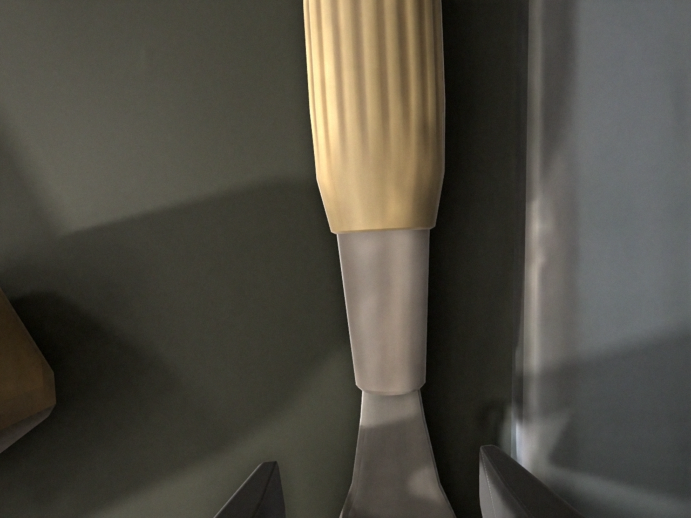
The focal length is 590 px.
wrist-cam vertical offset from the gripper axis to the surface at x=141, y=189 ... Up 47 mm
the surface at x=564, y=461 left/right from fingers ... Right 40 mm
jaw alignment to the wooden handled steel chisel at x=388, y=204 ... Right 1 mm / up 50 mm
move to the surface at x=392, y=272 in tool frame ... Right 2 mm / up 38 mm / forward 12 mm
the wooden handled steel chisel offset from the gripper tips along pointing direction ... 13 mm
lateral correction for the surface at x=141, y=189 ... Left
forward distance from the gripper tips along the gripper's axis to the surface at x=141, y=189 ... 38 mm
